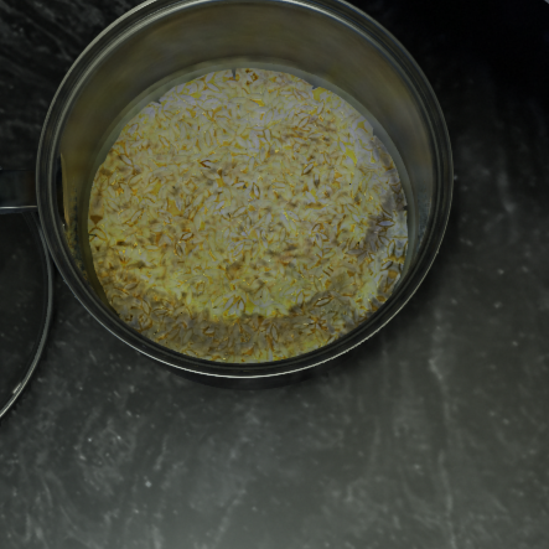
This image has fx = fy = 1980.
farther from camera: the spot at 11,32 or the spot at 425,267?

The spot at 11,32 sits farther back.

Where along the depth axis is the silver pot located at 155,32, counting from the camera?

Depth: 34.2 inches.

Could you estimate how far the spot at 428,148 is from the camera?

Depth: 33.5 inches.

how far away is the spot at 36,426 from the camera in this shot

The depth is 35.9 inches.

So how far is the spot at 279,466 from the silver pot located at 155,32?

Roughly 8.0 inches in a straight line.

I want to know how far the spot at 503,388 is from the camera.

Somewhere near 36.0 inches.

